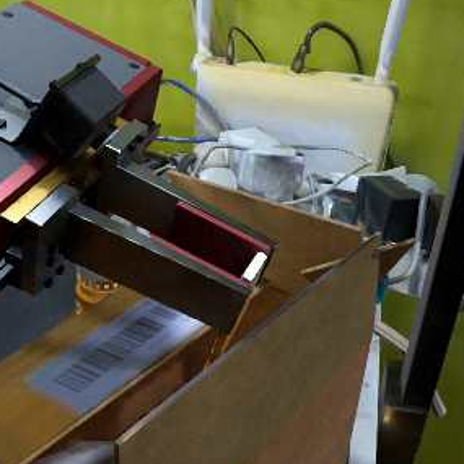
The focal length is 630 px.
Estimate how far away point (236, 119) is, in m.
0.668
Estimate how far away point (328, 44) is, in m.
0.683
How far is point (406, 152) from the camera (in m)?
0.736
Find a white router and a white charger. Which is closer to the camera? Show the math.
White router: at (228, 87), depth ≈ 65.0 cm
White charger: at (254, 173), depth ≈ 54.4 cm
Depths: 54.4 < 65.0
Closer: white charger
